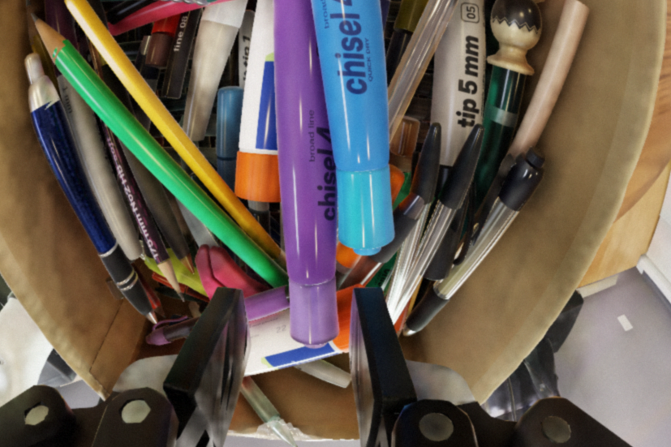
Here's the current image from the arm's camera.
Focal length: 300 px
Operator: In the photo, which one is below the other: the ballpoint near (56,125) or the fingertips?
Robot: the fingertips
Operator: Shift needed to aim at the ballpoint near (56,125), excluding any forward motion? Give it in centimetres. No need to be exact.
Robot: 9 centimeters to the left, then 6 centimeters up
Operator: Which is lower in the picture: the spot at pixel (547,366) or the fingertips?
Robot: the spot at pixel (547,366)
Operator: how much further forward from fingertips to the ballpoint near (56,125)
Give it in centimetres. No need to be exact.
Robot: 2 centimeters
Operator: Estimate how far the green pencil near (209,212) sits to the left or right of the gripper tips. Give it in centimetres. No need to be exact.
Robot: 3 centimeters to the left
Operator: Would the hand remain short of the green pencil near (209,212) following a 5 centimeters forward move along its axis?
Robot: no
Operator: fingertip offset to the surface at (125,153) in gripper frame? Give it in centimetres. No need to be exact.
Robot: 7 centimeters to the left, then 4 centimeters up, then 4 centimeters forward
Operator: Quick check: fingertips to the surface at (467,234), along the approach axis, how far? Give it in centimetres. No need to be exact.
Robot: 3 centimeters
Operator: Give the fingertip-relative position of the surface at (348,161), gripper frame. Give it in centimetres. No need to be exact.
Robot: 1 centimeter to the right, then 4 centimeters up, then 1 centimeter forward
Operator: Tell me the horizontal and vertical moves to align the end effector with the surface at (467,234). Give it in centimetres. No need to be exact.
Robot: 6 centimeters to the right, then 1 centimeter up
